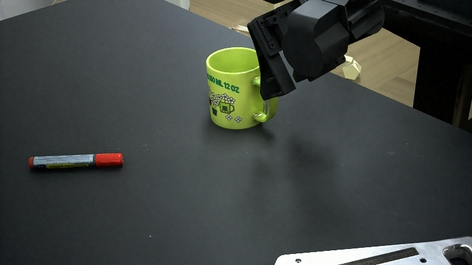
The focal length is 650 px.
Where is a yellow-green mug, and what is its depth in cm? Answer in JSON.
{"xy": [236, 100], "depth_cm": 93.8}
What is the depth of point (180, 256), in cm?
74.8
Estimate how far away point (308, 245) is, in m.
0.754
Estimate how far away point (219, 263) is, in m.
0.735
